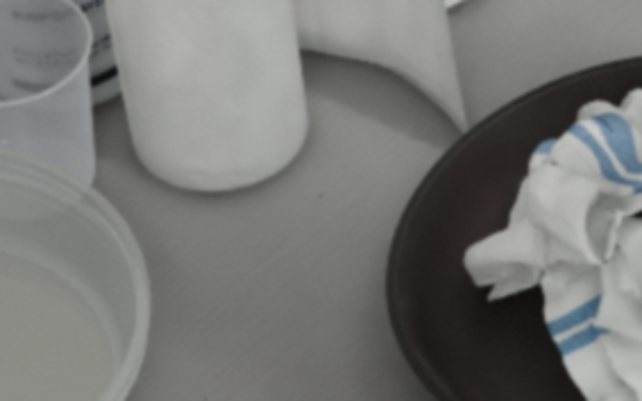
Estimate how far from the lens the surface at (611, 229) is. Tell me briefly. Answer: Roughly 2.15 meters.
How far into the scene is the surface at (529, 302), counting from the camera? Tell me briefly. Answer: It's roughly 2.27 meters from the lens.
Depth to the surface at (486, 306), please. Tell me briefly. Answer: About 2.27 meters.
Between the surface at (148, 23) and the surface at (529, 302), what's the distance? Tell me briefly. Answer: Approximately 0.27 meters.
